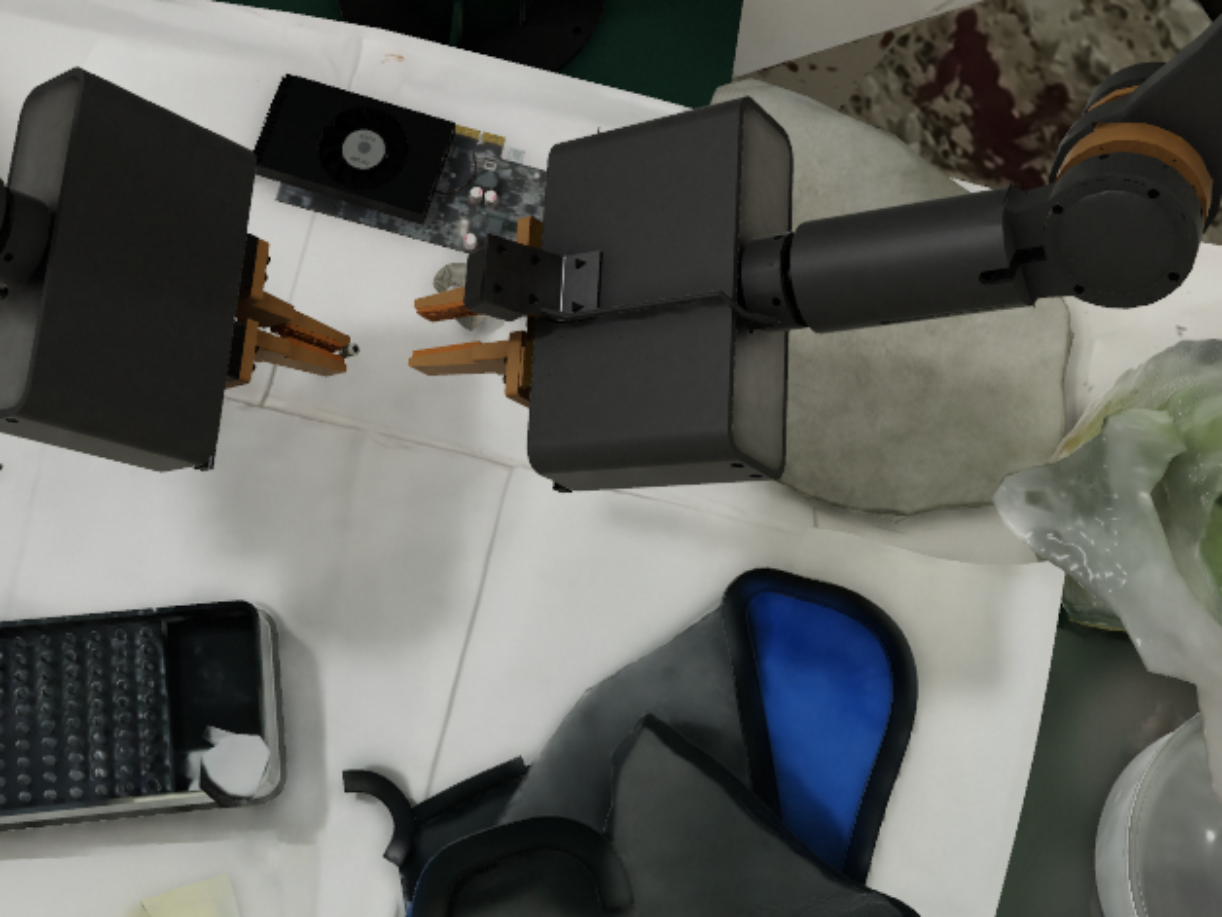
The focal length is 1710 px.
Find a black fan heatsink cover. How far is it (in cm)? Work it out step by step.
Location: (314, 127)
Endpoints: (352, 204), (382, 101)
Size in the image = sqrt((382 - 352)^2 + (204 - 101)^2) = 107 px
Real size ≈ 5.7 cm
Distance = focal length * real size / size in the image = 1710 * 5.7 / 107 = 91.1 cm
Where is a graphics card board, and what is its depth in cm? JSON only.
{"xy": [446, 222], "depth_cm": 89.6}
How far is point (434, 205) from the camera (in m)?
0.90
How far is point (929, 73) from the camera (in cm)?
181.3
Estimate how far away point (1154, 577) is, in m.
0.73
